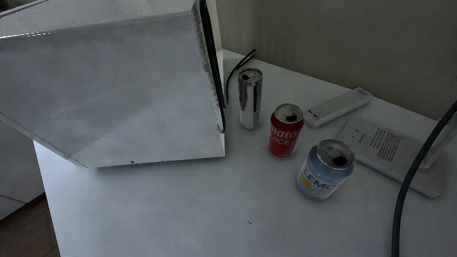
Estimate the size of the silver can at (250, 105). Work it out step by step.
Actual size ≈ 15.8 cm
Endpoints: (250, 67), (250, 128)
Apparent size = 128 - 67 = 61 px
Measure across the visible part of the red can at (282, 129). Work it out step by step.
Actual size ≈ 6.5 cm
Endpoints: (270, 125), (300, 135)
Apparent size = √((300 - 270)² + (135 - 125)²) = 32 px
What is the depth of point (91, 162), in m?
0.399
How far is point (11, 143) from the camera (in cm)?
91.3
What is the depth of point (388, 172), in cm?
33.8
